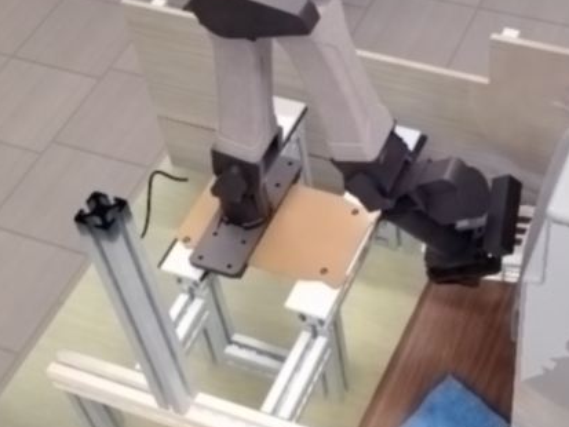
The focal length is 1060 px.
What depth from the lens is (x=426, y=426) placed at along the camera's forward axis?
49.47 inches

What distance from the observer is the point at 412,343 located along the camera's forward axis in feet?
4.393

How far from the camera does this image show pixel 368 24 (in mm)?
3078

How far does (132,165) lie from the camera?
2830 mm

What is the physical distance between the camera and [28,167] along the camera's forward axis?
2.876m

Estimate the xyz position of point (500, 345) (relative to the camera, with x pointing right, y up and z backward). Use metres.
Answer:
(0.273, -0.166, -1.320)

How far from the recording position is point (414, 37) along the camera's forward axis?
9.895ft

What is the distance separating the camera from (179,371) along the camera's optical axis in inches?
49.15

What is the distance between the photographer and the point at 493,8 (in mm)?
3054

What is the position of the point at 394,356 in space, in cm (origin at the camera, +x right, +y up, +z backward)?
(14.0, -18.0, -133.1)

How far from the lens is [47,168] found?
2863 mm

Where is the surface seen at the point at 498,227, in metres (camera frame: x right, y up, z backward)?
(0.238, -0.016, -1.169)
